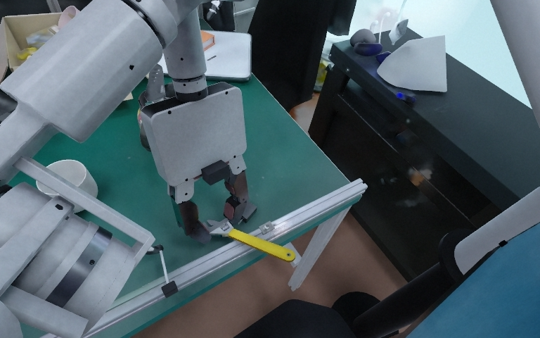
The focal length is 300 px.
Query: Based on this photo, what's the distance between the yellow adjustable wrench @ (222, 231) and the light grey pointed sheet @ (417, 65)?
Result: 94.3 cm
Query: Based on this photo, what's the distance between the surface at (150, 46) and the surface at (278, 127)?
Result: 61.3 cm
Query: Based on this photo, what's the distance between the surface at (43, 125) and the surface at (42, 321)?
Result: 14.7 cm
Query: Based on this photo, what's the distance between the surface at (245, 83) and the surface at (5, 122)?
Result: 79.7 cm
Query: The light grey pointed sheet @ (417, 65) nearer to the lens than the yellow adjustable wrench @ (222, 231)?
Result: No
Query: Distance from camera: which is greater, the surface at (323, 327) or the surface at (5, 122)?
Result: The surface at (323, 327)
Query: Which is the more distant of the surface at (43, 125) and the surface at (150, 46)?
Result: The surface at (150, 46)
Query: How far off is the surface at (42, 321) from whoever took this picture?
Result: 21.8 cm
